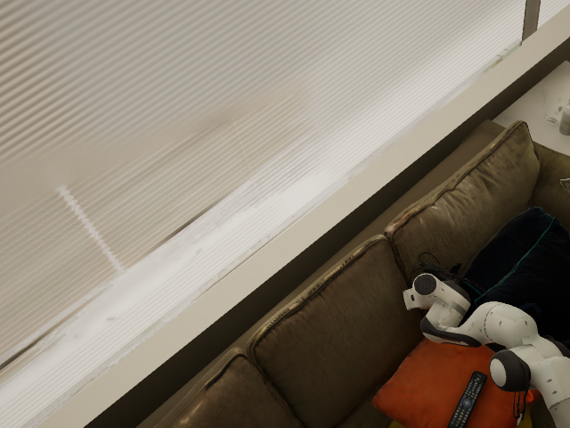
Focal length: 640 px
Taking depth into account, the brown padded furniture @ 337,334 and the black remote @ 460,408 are 44 centimeters apart.
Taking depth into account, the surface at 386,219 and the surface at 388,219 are 1 centimeter apart.
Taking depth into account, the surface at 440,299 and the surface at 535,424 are 60 centimeters apart.
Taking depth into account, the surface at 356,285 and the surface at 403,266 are 21 centimeters apart.
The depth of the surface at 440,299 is 196 centimeters.
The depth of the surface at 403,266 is 225 centimeters.
